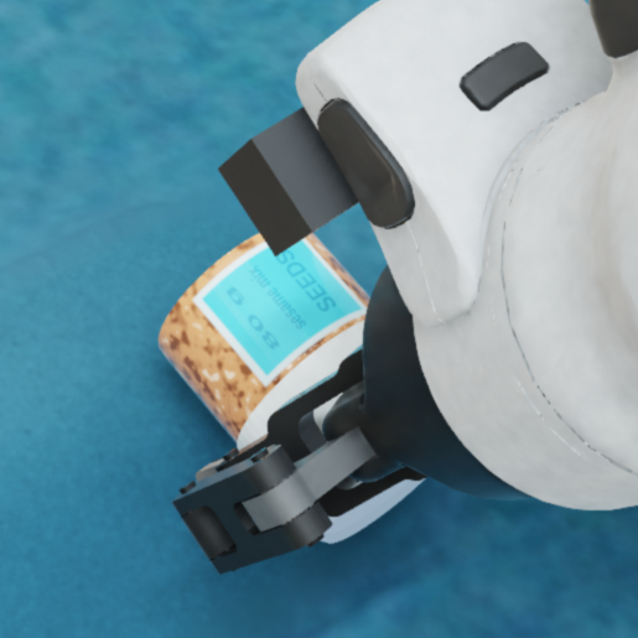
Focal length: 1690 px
How far from the camera would you say the seed jar seen at [283, 311] is? Roughly is fine.
About 52 cm

How far from the camera would you say point [170, 200] is? Roughly is fine.
About 60 cm

How far from the camera would you say point [317, 529] is? Roughly is fine.
About 43 cm

